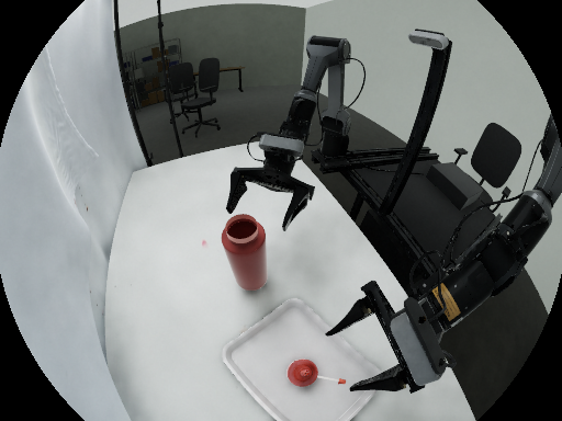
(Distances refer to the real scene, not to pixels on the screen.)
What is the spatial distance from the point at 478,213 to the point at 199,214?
3.689 feet

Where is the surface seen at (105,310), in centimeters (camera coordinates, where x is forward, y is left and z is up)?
(29.5, 41.5, -23.8)

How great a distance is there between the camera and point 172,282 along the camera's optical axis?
0.378 meters

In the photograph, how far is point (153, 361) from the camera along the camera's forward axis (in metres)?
0.248

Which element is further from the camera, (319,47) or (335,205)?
(335,205)

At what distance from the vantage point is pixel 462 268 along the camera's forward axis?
0.478 ft

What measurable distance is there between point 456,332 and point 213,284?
158.3 cm

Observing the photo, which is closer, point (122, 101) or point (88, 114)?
point (88, 114)

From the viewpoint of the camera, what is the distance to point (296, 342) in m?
0.306

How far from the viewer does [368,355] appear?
0.281m

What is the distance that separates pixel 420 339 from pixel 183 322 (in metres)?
0.391

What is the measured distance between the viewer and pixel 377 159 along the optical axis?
0.751 metres

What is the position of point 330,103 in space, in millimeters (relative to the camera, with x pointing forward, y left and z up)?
(542, -155, 333)

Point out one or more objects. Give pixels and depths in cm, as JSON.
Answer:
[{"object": "red sauce bottle", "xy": [247, 235], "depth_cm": 35.6}]

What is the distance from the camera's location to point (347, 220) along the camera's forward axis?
0.526 meters

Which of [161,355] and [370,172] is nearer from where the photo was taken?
[161,355]

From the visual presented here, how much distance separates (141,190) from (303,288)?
25.25 inches

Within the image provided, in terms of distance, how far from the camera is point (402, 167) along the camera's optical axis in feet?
1.471
